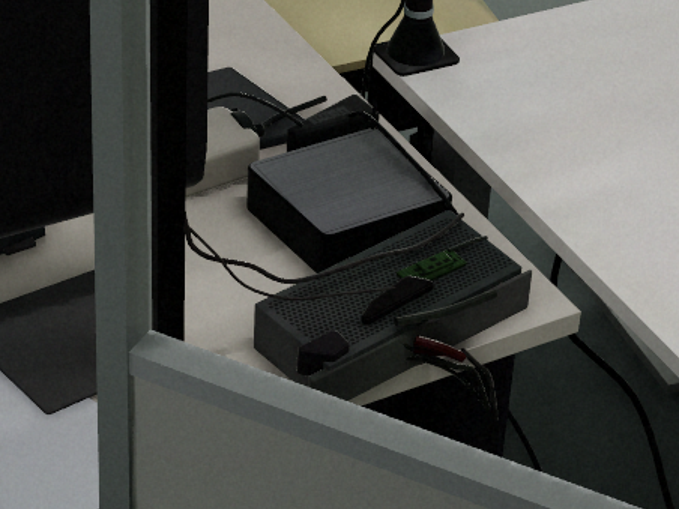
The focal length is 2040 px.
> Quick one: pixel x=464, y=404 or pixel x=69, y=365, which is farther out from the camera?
It would be pixel x=464, y=404.
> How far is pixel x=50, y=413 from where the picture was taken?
Maybe 1.72 m.
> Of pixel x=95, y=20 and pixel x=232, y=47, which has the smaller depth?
Pixel x=95, y=20 is nearer.
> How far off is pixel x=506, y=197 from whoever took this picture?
1.98 m.
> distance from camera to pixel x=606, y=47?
Its depth is about 2.19 m.
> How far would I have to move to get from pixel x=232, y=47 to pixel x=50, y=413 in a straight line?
It's about 0.63 m.
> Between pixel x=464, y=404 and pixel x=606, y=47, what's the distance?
roughly 0.42 m
